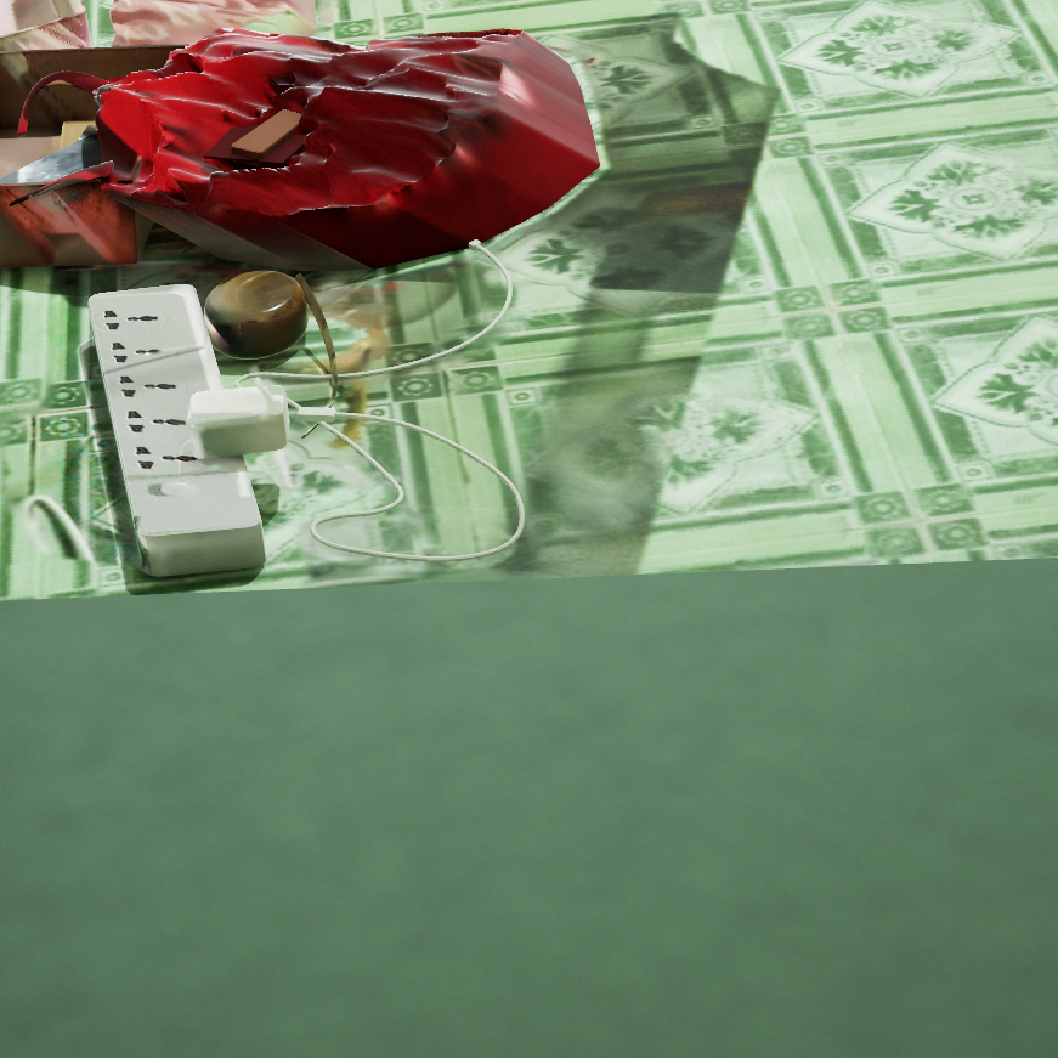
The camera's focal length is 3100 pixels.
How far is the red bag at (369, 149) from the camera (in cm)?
276.9
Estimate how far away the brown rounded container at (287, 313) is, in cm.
269.9
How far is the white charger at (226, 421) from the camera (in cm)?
234.0
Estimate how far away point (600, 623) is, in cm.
216.8
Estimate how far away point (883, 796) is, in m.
1.982
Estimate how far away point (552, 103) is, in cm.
281.8
